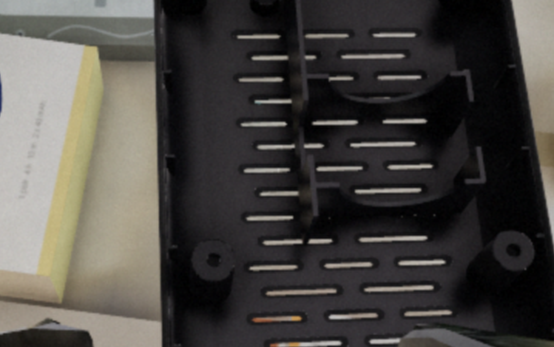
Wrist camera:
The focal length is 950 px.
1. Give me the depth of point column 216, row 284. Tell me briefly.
Estimated at 19.3 cm.
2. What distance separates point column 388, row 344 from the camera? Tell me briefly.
20.9 cm from the camera.
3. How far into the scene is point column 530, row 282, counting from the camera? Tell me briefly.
Approximately 21.2 cm.
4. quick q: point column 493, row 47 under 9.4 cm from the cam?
No
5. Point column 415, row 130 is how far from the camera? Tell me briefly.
The depth is 22.9 cm.
